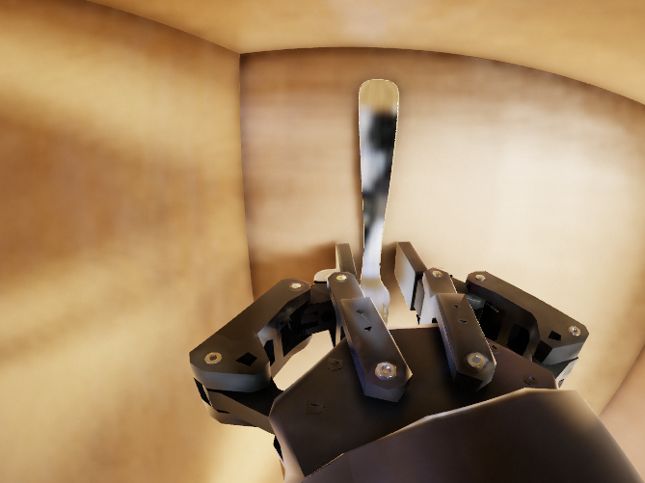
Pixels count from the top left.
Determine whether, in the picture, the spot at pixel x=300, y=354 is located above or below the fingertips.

below

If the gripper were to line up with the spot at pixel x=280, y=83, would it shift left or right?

left

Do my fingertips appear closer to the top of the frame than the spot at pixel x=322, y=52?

no

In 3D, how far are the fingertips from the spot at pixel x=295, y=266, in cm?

4.7

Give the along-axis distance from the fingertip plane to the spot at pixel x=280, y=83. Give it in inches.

0.5

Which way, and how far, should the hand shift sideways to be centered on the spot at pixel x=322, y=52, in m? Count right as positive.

-0.028

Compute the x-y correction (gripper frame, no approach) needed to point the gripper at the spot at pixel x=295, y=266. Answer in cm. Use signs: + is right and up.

[-4.4, -1.1]

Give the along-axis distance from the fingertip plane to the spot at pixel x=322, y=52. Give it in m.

0.009

